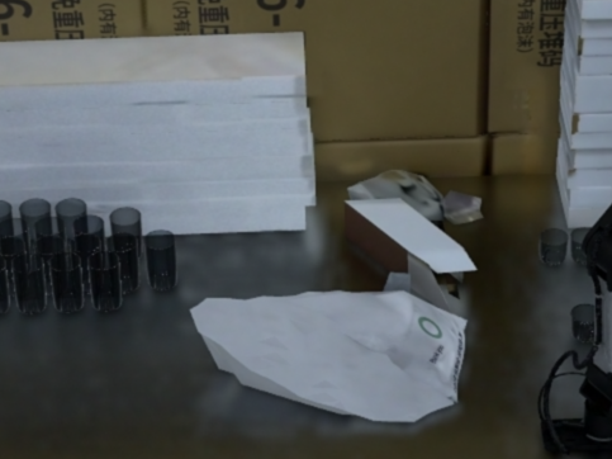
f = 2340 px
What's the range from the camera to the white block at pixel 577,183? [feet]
14.3 ft
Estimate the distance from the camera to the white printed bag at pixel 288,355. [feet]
13.2 ft
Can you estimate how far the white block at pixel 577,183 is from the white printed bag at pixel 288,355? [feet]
2.3 ft
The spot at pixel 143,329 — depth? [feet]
13.8 ft
